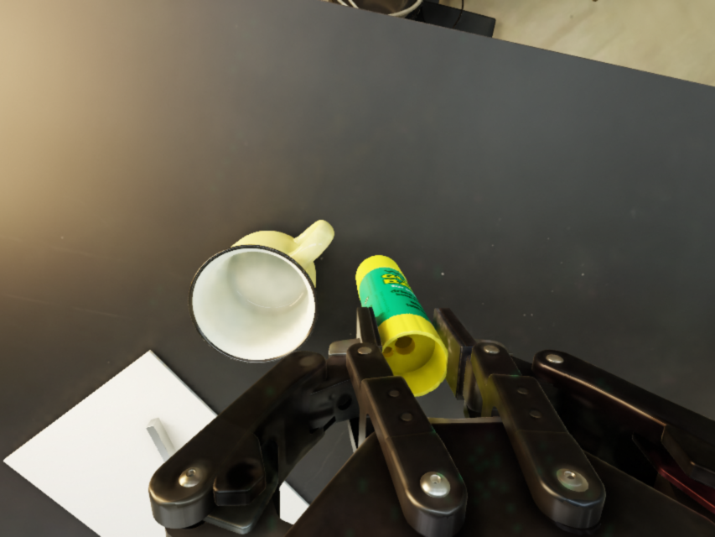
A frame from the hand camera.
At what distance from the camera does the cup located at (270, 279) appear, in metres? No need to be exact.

0.36 m.

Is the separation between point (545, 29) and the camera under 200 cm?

Yes.

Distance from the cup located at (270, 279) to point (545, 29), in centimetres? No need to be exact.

106 cm.

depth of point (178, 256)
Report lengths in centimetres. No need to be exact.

35 cm.

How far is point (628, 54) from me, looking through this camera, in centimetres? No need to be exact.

102 cm.

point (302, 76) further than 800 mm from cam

No.

